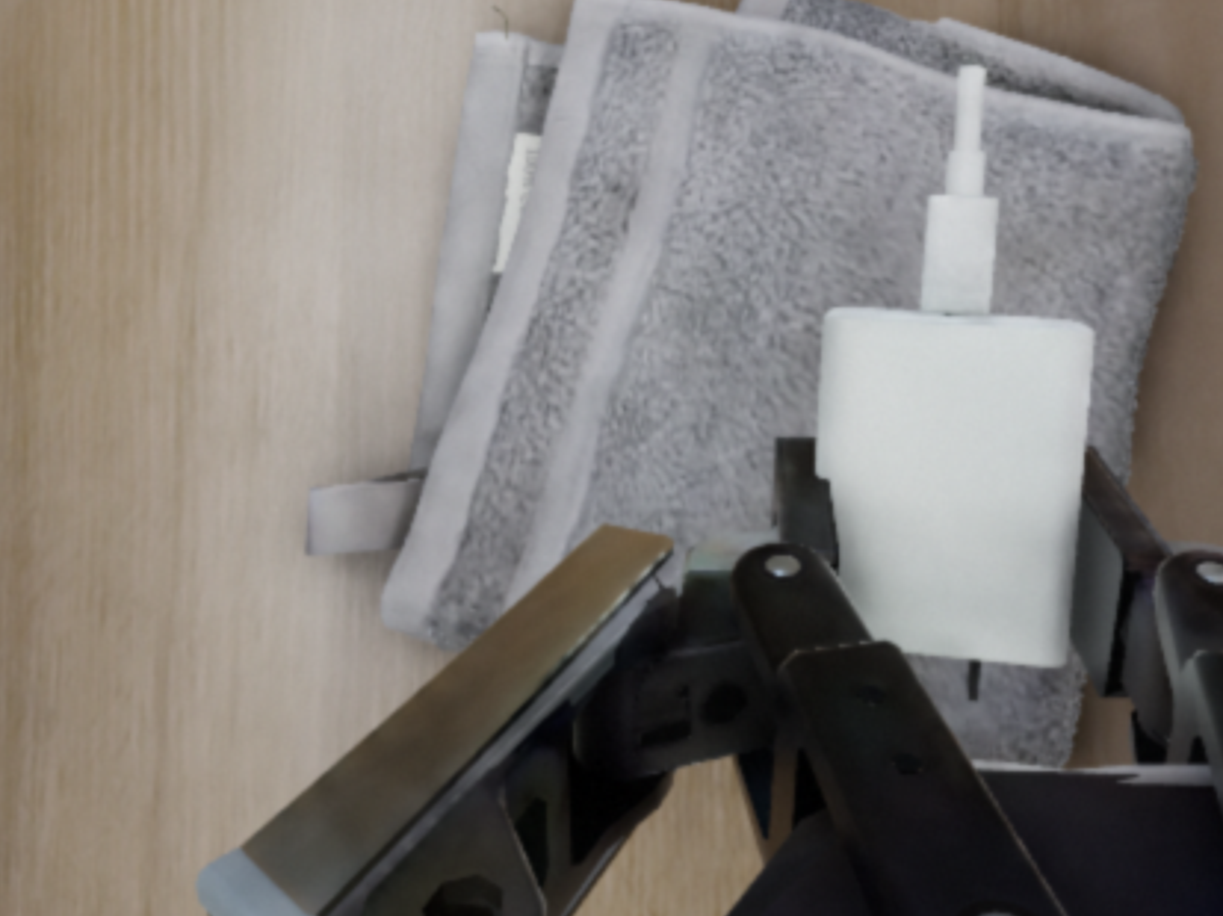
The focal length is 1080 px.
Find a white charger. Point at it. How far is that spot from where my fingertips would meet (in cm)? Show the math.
Where the fingertips would meet: at (926, 490), depth ≈ 17.3 cm
White charger: at (911, 491), depth ≈ 15.0 cm
Ahead = object depth - fingertip depth = 15.0 - 17.3 = -2.3 cm
Right of the fingertips ≈ -0.6 cm
Down from the fingertips ≈ -0.3 cm
Straight-line distance = √(ahead² + right² + down²) = √((-2.3)² + (-0.6)² + (-0.3)²) = 2.4 cm
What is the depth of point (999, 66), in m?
0.290
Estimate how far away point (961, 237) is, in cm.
15.6
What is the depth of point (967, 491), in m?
0.149
